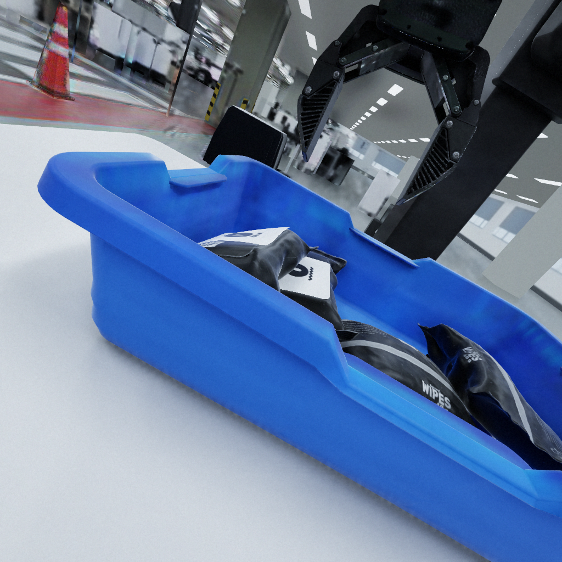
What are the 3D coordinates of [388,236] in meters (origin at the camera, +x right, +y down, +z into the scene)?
(0.300, -0.124, 0.871)

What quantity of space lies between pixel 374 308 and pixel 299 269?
12.0cm

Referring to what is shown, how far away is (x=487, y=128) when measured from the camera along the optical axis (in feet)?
2.352

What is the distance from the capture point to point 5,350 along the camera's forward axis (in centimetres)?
12.6

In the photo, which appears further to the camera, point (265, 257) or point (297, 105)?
point (297, 105)

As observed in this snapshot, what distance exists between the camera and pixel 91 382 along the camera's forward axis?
132 millimetres

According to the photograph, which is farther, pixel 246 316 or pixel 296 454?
pixel 296 454

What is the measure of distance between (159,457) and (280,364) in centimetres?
5.9

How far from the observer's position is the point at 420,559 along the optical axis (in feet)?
0.443

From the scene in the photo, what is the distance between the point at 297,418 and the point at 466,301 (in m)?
0.244

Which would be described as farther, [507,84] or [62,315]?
[507,84]

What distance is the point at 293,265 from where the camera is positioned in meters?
0.208

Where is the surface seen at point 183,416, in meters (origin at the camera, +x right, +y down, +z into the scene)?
(-0.043, 0.060, 0.138)

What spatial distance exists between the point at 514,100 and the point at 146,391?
35.82 inches

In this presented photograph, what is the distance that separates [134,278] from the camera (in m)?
0.118

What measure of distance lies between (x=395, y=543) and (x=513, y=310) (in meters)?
0.247

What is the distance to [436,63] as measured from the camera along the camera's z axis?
0.783 feet

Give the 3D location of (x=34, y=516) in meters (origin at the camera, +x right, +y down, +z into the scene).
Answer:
(-0.072, 0.069, 0.091)

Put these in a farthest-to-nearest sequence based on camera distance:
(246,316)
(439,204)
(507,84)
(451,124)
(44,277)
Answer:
(439,204)
(507,84)
(451,124)
(44,277)
(246,316)

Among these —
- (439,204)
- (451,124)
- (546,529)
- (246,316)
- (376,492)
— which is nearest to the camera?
(246,316)

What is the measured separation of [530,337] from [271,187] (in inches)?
10.56

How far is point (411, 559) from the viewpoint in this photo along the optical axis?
13.3 cm

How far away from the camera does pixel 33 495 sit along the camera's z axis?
0.095 meters
